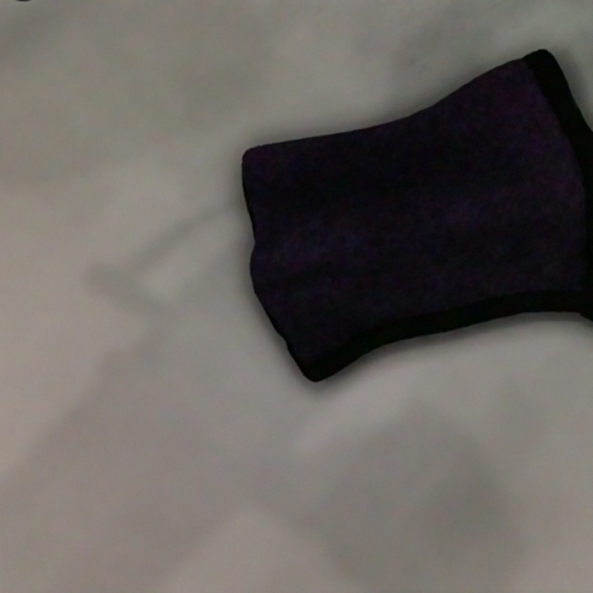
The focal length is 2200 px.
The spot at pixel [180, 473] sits 76.5 cm from the camera.
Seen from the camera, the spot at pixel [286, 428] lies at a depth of 76.8 cm.
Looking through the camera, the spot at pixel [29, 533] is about 75.9 cm away.
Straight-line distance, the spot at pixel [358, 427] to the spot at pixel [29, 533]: 12.0 cm.
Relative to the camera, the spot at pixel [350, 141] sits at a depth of 78.5 cm.
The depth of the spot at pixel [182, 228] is 79.3 cm.
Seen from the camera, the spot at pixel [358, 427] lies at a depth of 76.8 cm.
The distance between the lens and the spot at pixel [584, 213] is 77.6 cm.
